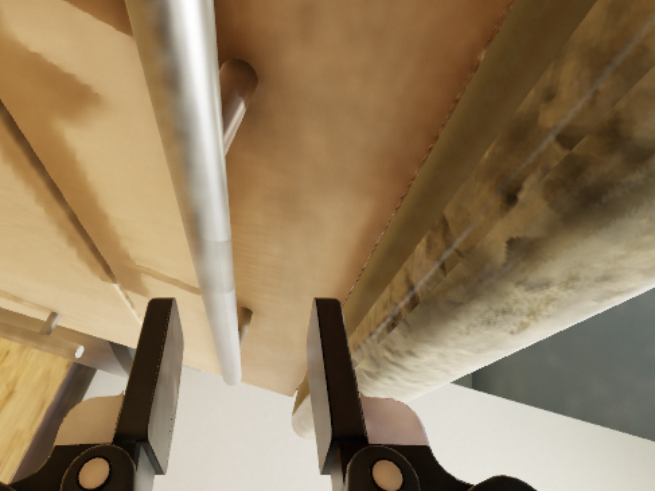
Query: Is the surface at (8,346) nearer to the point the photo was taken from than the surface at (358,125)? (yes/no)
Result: No.
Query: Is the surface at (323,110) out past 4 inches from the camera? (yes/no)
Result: No.
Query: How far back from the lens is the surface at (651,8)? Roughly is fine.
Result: Approximately 2 inches.
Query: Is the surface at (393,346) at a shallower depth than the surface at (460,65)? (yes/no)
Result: No.
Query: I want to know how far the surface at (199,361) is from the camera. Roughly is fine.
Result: Approximately 12 inches.
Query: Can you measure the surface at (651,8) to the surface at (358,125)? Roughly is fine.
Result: Approximately 2 inches.
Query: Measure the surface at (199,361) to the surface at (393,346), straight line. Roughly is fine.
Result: Approximately 9 inches.
